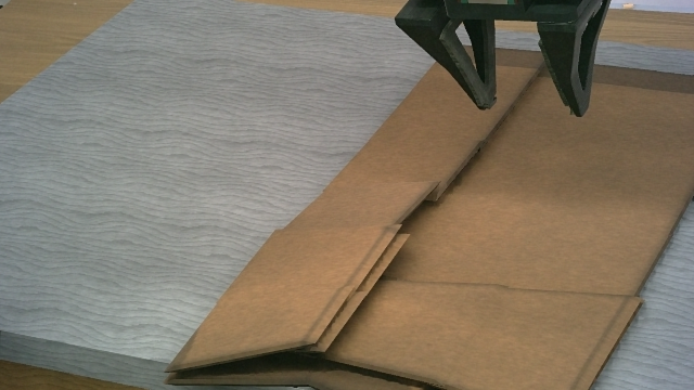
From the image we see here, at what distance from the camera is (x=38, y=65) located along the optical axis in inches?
63.37

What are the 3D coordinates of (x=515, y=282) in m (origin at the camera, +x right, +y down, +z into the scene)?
(0.091, 0.047, 1.090)

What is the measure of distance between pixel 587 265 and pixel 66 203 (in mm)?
327

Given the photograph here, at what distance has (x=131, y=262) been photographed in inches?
45.40

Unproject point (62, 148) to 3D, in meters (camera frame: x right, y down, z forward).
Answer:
(-0.181, -0.029, 1.289)

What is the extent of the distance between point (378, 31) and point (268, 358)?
0.42 m

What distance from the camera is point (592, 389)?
3.291 ft

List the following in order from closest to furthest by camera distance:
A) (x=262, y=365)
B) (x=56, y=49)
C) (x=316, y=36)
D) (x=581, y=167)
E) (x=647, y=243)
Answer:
(x=262, y=365) < (x=647, y=243) < (x=581, y=167) < (x=316, y=36) < (x=56, y=49)

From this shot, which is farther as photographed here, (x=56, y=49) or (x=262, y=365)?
(x=56, y=49)

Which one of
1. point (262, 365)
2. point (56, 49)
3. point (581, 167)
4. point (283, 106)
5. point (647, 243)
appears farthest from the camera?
point (56, 49)

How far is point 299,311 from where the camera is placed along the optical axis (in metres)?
1.04

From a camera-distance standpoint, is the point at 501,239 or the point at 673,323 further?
the point at 501,239

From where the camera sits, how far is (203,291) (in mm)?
1118

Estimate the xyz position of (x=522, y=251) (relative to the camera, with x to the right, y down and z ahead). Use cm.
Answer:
(9.7, 3.1, 111.8)

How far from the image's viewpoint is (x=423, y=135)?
1.24m

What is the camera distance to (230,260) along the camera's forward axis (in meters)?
1.15

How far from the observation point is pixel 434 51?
1050 mm

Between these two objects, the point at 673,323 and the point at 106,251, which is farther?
the point at 106,251

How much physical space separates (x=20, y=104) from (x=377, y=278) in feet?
1.25

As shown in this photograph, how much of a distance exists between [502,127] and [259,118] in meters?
0.16

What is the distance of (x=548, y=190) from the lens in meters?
1.18

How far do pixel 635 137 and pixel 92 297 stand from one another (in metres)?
0.34

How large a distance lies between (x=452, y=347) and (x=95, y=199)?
297 mm
